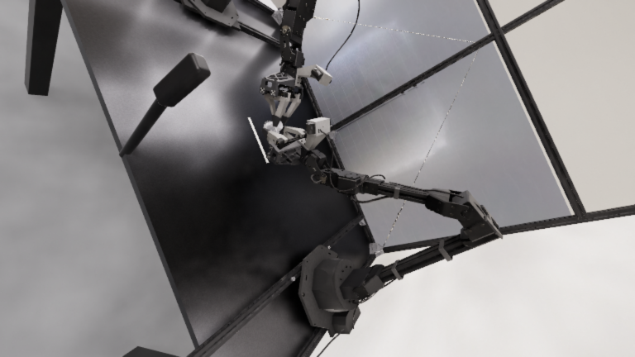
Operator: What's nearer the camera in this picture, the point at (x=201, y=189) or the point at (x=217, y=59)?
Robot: the point at (x=201, y=189)
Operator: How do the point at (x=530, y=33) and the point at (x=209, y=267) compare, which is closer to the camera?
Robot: the point at (x=209, y=267)
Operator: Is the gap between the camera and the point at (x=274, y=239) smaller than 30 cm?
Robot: no
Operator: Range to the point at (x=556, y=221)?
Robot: 65.4 cm
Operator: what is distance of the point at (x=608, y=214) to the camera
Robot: 60.2 cm
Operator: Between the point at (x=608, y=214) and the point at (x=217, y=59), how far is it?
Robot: 116.3 cm
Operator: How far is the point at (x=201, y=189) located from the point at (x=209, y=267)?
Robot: 16.4 cm
